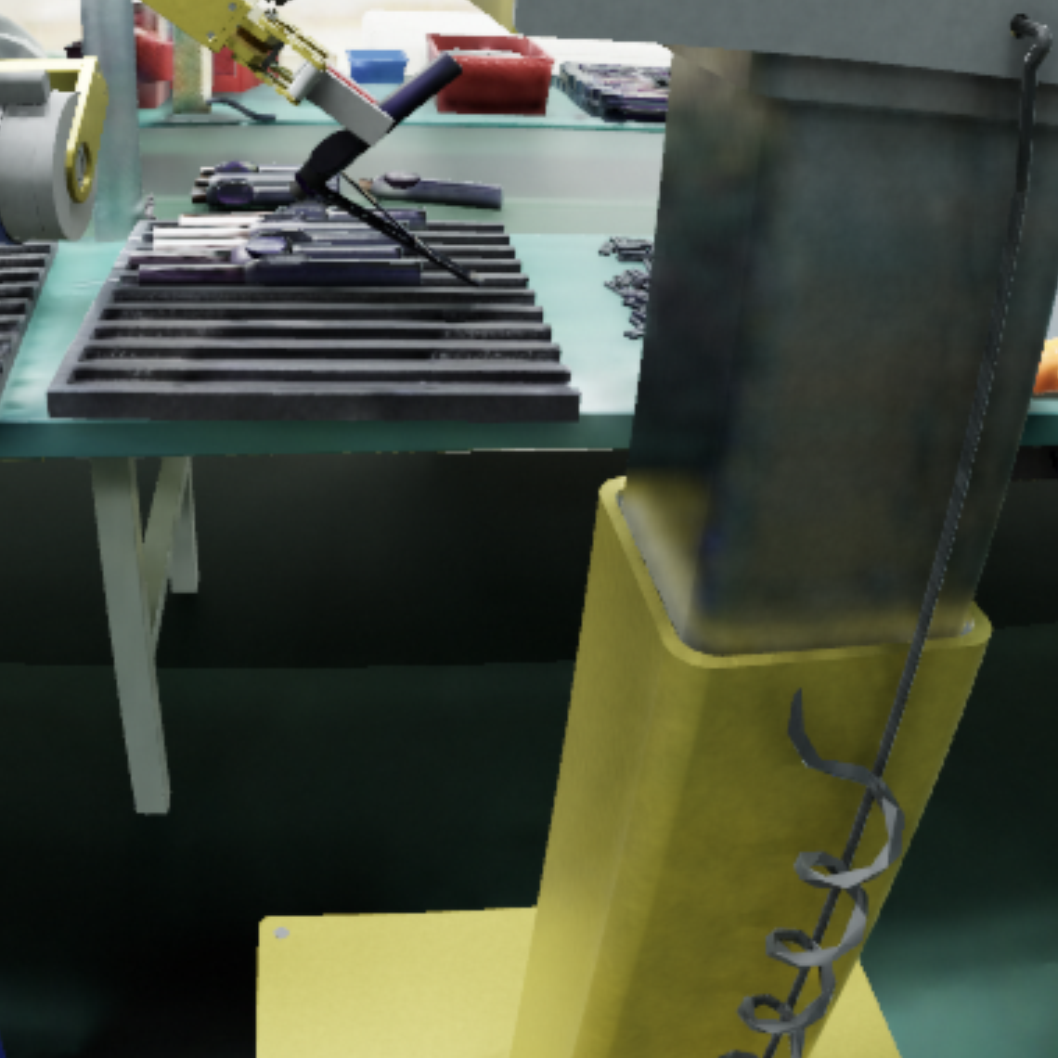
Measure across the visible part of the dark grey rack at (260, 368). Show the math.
Actual size ≈ 33.3 cm
Edge pixels: (84, 319), (542, 322)
Size in the image = sqrt((542 - 84)^2 + (322 - 319)^2) = 458 px
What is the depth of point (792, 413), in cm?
36.6
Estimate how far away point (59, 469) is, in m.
2.151
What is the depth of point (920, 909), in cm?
119.7
